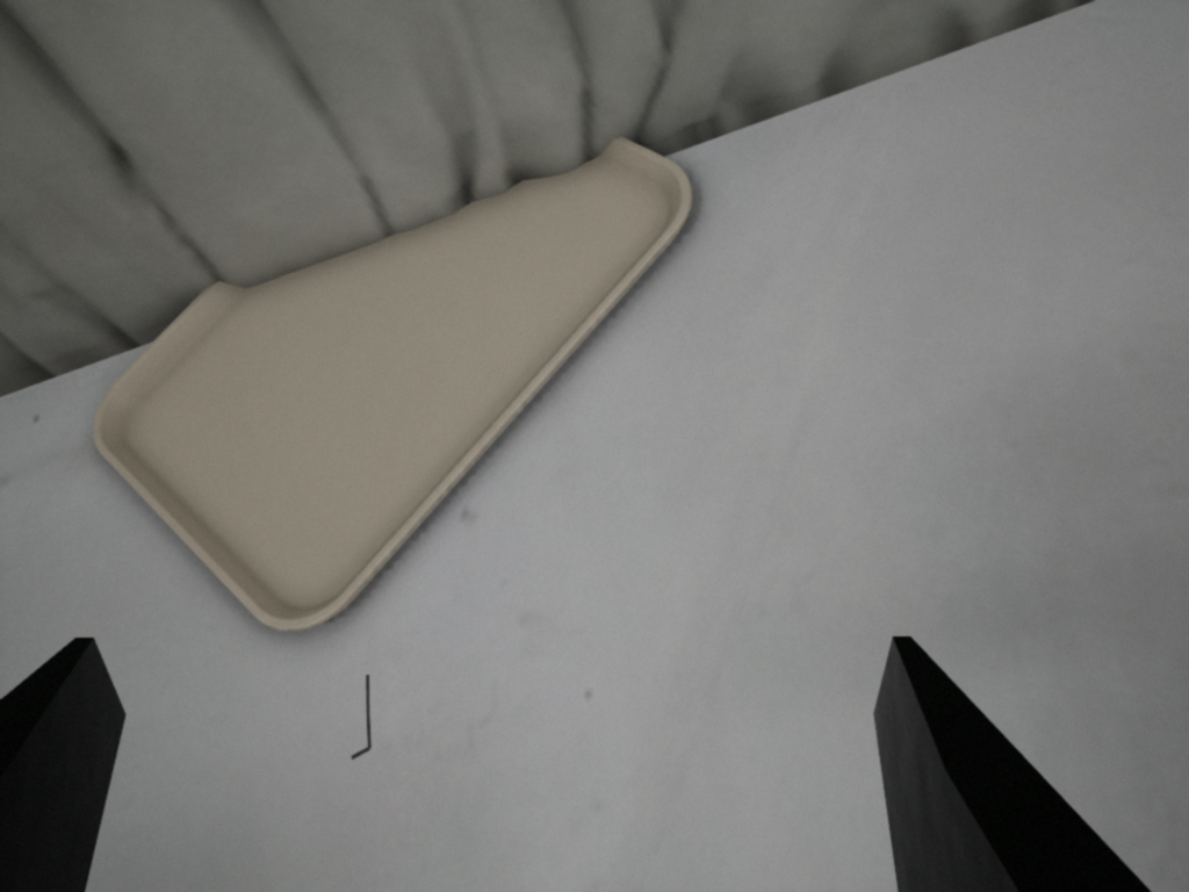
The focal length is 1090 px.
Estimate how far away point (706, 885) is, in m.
0.341
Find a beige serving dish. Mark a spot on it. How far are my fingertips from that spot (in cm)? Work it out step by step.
Where the fingertips would meet: at (497, 690), depth ~ 9.4 cm
Beige serving dish: at (362, 371), depth ~ 48.0 cm
Forward = object depth - fingertip depth = 48.0 - 9.4 = 38.6 cm
Right of the fingertips ~ -9.4 cm
Down from the fingertips ~ -5.4 cm
Total distance = sqrt(forward**2 + right**2 + down**2) = sqrt(38.6**2 + (-9.4)**2 + (-5.4)**2) = 40.1 cm
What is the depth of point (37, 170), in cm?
44.6
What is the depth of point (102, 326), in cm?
53.5
